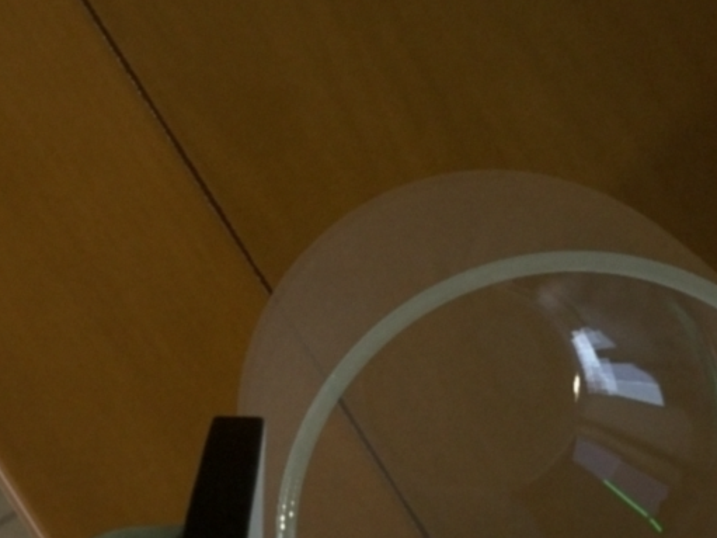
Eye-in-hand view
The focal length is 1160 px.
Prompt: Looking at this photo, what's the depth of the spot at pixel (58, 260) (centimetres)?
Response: Around 28.8 cm.

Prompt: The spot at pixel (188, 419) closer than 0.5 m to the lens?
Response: Yes

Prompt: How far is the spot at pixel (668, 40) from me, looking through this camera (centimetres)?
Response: I'd say 29.3 cm.

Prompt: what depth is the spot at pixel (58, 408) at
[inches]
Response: The depth is 11.4 in.

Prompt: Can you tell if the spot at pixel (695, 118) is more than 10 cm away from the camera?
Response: Yes

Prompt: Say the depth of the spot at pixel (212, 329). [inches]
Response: Roughly 11.4 in from the viewpoint.

